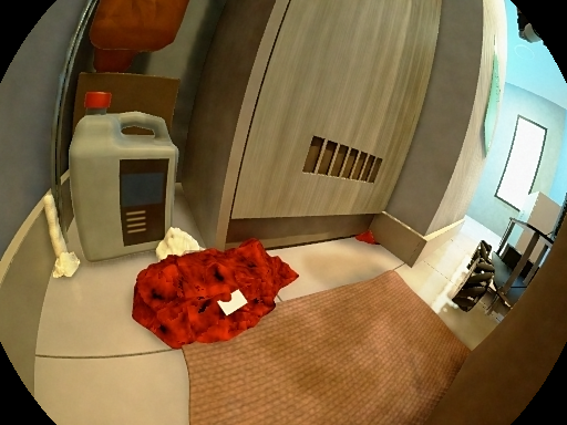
| camera-nearest of the wardrobe door at (318, 164) and the jug at (106, 188) | The jug. |
| est. distance the jug at (106, 188) to the red cloth at (179, 313) | 21.0cm. |
| depth at the white lumpy stick at (66, 265) | 22.2cm. |
| nearer item, the spot at pixel (385, 182) vs the spot at pixel (127, 174) | The spot at pixel (127, 174). |
